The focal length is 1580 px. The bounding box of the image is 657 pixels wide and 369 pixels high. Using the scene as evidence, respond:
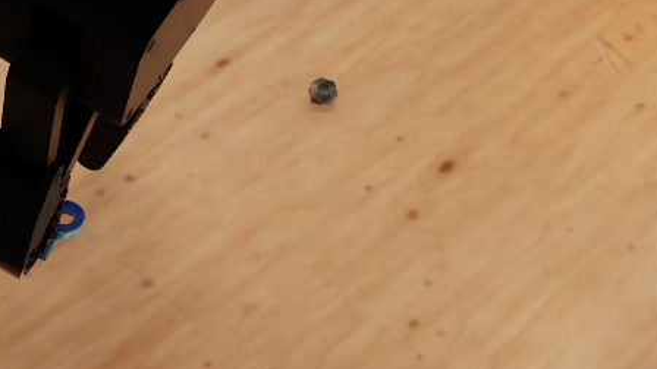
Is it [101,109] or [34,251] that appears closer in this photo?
[101,109]

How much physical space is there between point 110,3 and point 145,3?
1.0 cm

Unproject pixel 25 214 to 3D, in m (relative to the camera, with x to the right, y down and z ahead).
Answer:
(-0.100, 0.010, 0.522)

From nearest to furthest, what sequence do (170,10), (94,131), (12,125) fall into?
1. (170,10)
2. (12,125)
3. (94,131)

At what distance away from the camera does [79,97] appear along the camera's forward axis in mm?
487

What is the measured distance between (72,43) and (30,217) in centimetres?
7.2

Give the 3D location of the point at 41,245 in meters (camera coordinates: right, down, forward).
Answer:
(-0.100, 0.021, 0.553)

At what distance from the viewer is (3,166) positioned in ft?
1.698

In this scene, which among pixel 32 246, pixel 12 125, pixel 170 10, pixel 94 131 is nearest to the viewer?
pixel 170 10

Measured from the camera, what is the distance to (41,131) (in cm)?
49.5

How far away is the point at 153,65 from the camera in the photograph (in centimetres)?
48.7

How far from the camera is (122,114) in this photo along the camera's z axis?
484 mm

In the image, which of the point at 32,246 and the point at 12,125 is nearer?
the point at 12,125

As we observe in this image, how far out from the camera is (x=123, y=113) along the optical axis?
19.05 inches

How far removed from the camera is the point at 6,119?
499 mm

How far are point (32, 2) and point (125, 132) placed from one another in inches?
5.83

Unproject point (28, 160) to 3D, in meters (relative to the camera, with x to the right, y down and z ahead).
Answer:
(-0.098, -0.008, 0.514)

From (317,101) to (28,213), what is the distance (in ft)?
0.640

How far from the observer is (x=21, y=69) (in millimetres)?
475

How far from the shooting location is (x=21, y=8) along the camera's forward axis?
0.468m

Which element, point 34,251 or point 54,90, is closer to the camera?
point 54,90
